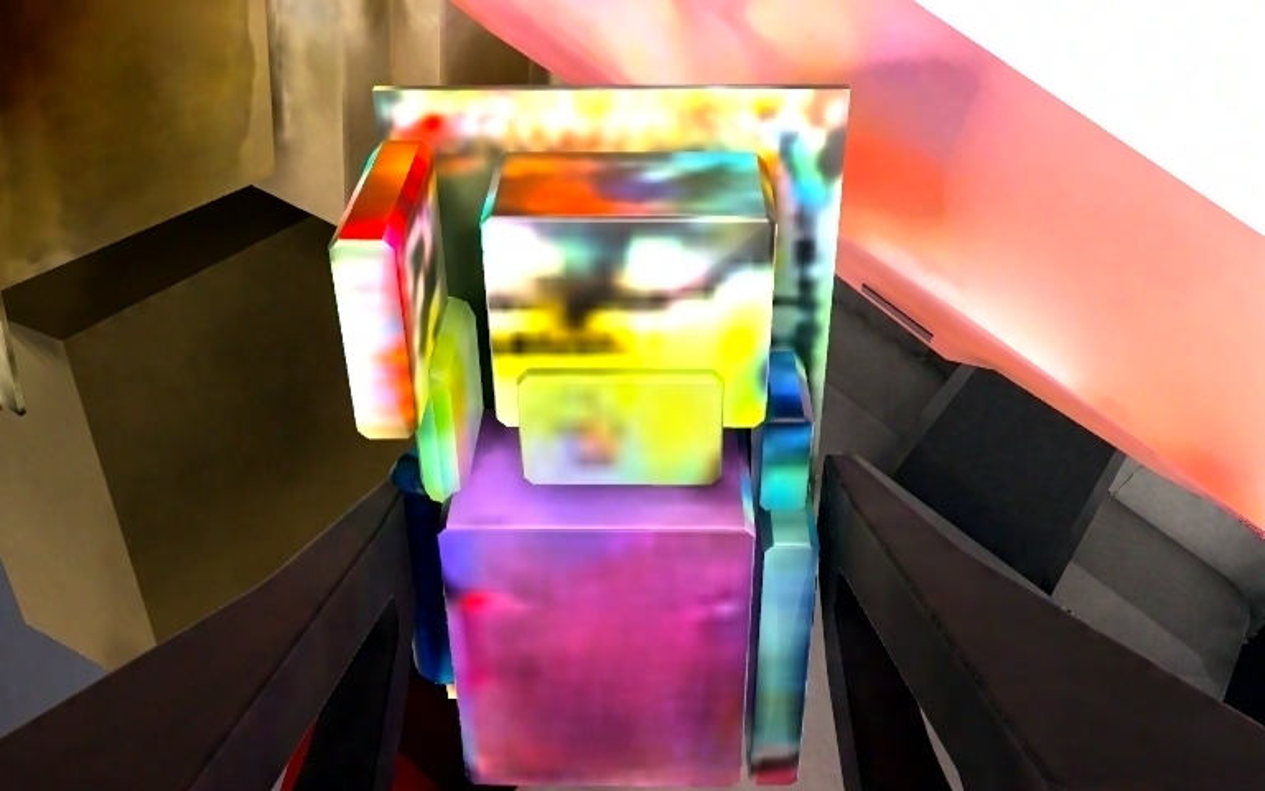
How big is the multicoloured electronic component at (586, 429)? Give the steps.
Real span ≈ 8.3 cm
Endpoints: (583, 785), (589, 85)
Span in pixels = √((589 - 583)² + (785 - 85)²) = 700 px
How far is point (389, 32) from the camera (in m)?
1.034
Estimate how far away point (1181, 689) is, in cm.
9.1
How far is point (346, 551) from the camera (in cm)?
12.7
